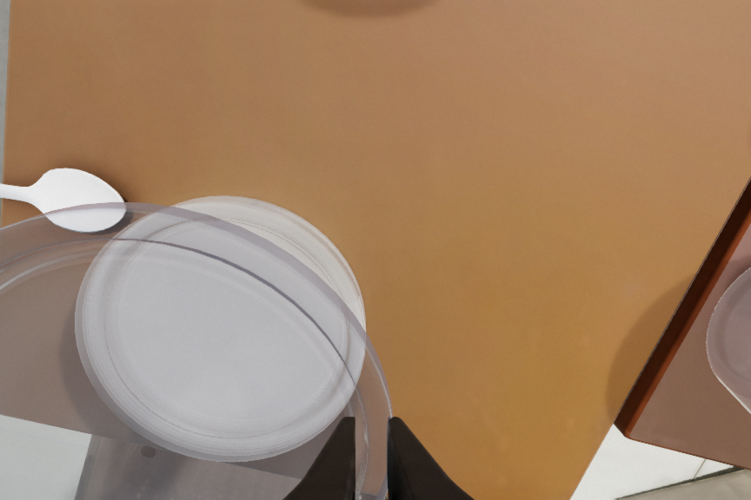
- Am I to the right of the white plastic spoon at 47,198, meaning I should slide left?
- yep
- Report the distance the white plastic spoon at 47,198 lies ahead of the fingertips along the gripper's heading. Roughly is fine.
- 8 cm
